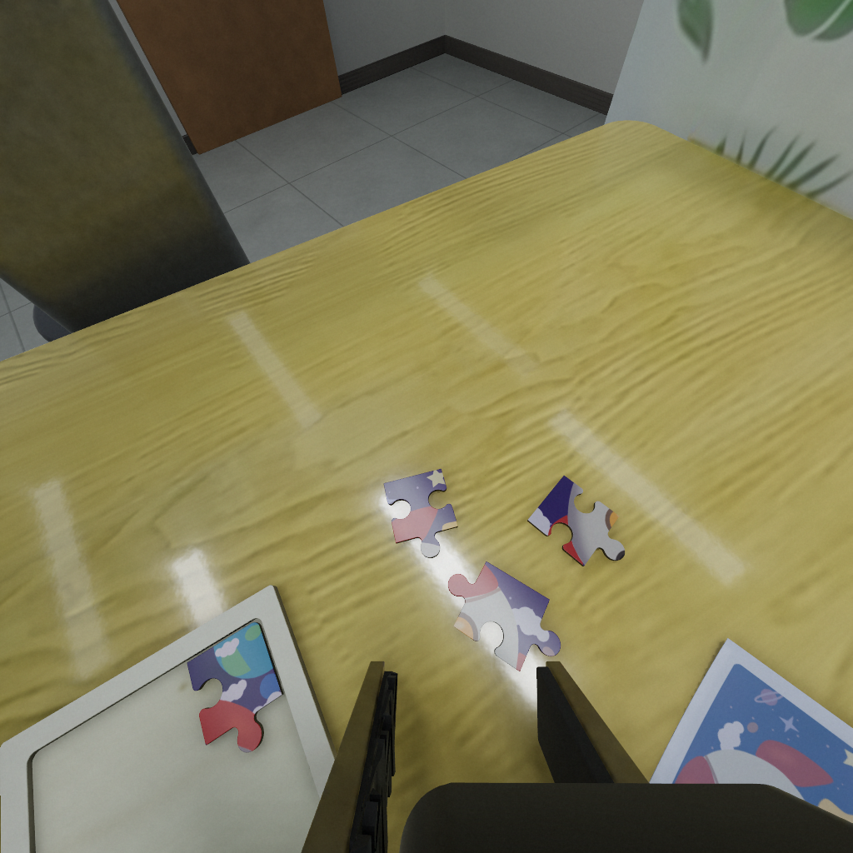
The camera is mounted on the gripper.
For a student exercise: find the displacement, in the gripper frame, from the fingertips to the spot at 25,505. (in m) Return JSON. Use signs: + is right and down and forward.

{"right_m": -0.220, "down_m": -0.039, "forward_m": 0.091}

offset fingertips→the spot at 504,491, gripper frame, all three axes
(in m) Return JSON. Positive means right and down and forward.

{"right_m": 0.028, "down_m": -0.047, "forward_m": 0.081}

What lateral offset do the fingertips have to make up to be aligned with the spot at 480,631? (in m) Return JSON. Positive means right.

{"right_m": 0.012}

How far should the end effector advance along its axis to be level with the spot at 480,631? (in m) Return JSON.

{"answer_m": 0.054}

